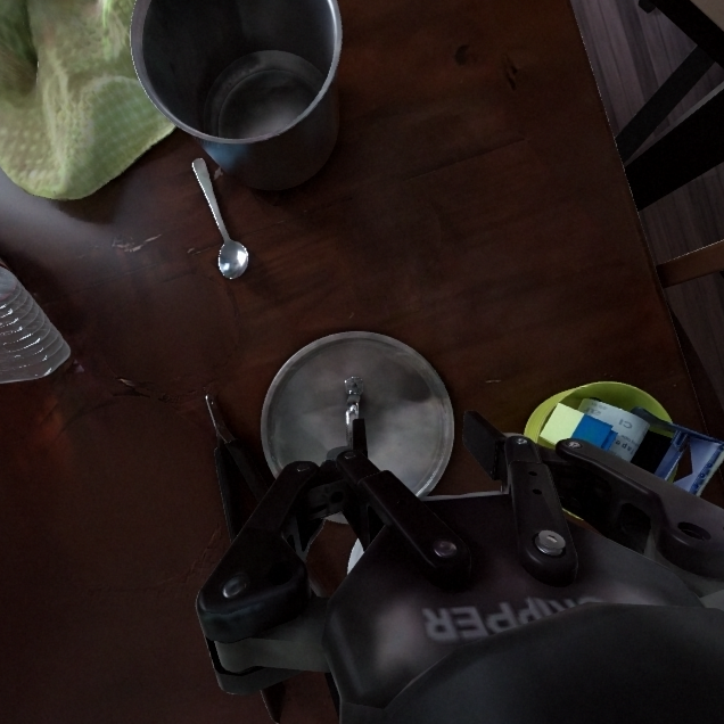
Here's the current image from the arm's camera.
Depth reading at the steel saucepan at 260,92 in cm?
31 centimetres

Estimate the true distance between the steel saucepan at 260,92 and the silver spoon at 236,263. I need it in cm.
17 centimetres

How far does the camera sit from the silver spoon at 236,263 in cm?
30 centimetres

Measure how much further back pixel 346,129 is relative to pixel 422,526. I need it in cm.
24 centimetres

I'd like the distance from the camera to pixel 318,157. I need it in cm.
28 centimetres

